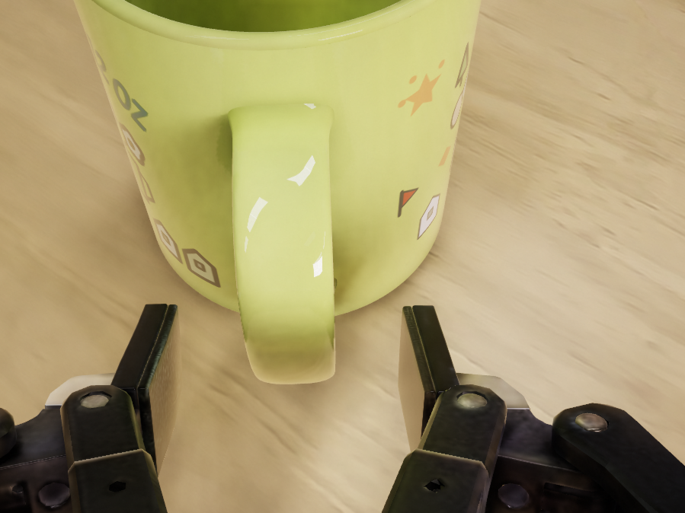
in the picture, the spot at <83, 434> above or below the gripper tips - Below
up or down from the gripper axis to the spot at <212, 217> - Up
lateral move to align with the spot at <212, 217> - Left by 17 millimeters
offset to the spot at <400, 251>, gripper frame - Right by 27 millimeters; up by 11 millimeters; forward by 25 millimeters
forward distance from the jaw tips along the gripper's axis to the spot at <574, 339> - 22 millimeters
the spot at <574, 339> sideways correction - Right by 72 millimeters
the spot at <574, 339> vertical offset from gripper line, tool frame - Down by 12 millimeters
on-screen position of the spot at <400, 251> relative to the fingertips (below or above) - Above
